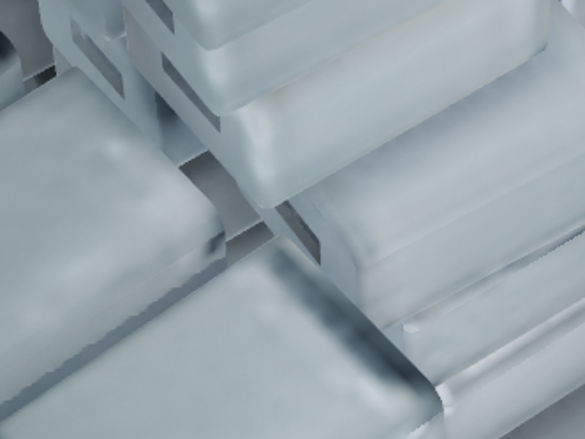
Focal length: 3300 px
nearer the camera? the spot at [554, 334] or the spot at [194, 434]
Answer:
spot at [194, 434]
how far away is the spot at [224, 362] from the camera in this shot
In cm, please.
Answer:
41.7
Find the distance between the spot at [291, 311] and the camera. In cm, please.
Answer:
42.1
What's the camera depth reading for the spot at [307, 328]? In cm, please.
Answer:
41.9
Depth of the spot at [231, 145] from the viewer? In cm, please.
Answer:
42.6
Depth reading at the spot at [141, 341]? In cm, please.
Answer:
41.9
